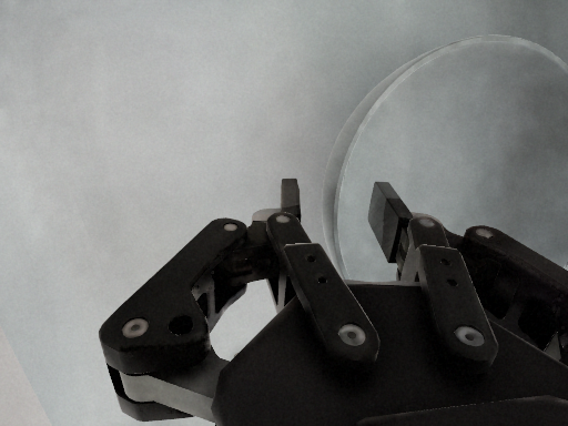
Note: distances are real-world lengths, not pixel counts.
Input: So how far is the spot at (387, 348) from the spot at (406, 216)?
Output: 7 centimeters
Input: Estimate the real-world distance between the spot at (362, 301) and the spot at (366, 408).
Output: 3 centimeters
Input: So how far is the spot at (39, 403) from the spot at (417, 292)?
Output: 14 centimeters
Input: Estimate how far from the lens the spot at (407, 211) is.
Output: 14 centimeters
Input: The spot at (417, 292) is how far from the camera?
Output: 10 centimeters
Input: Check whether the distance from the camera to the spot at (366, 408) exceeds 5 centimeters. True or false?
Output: true
